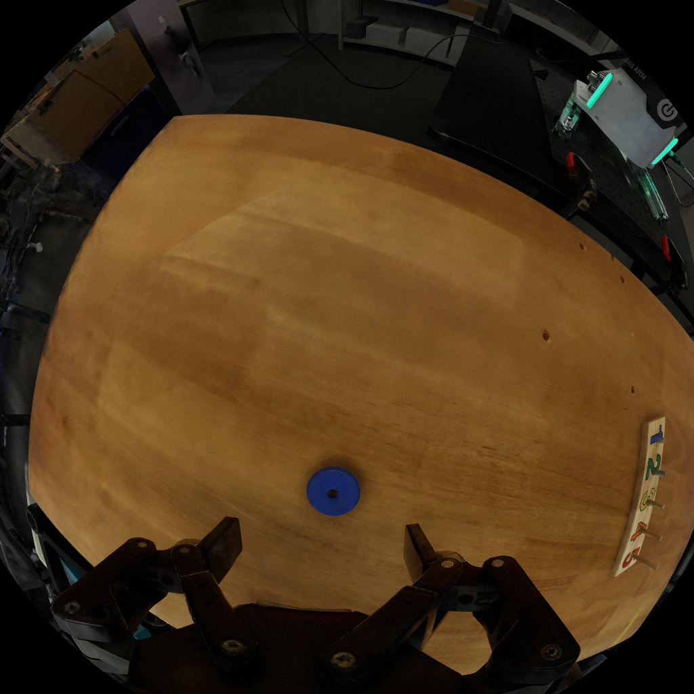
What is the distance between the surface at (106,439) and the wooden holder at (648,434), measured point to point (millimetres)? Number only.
584
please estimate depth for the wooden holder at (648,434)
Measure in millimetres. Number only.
175
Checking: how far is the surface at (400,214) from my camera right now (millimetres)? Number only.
219
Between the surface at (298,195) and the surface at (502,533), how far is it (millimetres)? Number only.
349
